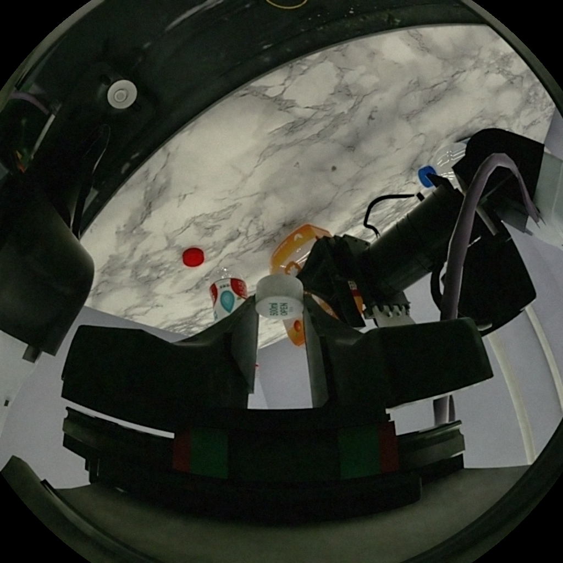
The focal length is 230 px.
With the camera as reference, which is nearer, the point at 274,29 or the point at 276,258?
the point at 274,29

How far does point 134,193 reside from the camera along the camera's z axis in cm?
20.0

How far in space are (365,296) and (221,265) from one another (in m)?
0.234

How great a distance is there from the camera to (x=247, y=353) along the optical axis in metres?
0.110

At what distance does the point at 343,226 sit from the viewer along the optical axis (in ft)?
1.196

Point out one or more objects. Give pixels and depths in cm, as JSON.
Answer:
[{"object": "red bottle cap", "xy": [194, 261], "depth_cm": 31.0}]

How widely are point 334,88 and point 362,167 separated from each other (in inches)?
4.70

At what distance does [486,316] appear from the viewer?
11.6cm

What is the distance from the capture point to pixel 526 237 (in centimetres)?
52.5

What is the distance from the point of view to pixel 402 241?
0.177 meters

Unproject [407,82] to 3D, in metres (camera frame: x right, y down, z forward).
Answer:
(0.138, -0.218, 0.164)

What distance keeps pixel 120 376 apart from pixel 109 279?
0.348 metres

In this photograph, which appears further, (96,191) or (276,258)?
(276,258)

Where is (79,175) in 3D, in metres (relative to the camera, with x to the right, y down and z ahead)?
(-0.156, -0.082, 0.121)

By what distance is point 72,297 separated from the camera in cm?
9.4

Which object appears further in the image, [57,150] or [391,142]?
[391,142]

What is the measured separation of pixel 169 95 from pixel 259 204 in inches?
6.57

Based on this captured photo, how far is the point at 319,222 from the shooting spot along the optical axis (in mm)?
339
